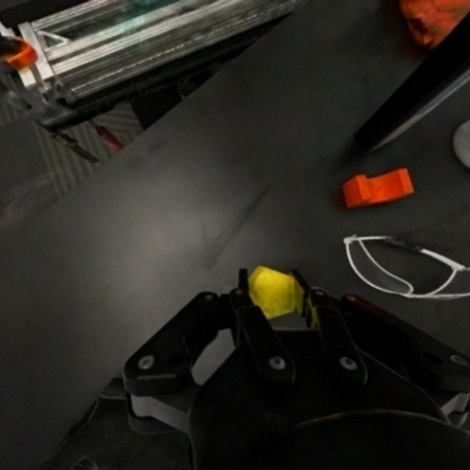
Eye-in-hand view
**Which direction, left or right, aligns the end effector with the orange toy block at (352, 192)?**
Right for the orange toy block at (352, 192).

**from the fingertips, is the black box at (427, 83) under 6 in away**
nope

**For alignment with the clear safety glasses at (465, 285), what lateral step should the arm take?**
8.8 in right.

**Estimate the camera's range to the orange toy block at (352, 192).**
Its depth is about 8.6 in.

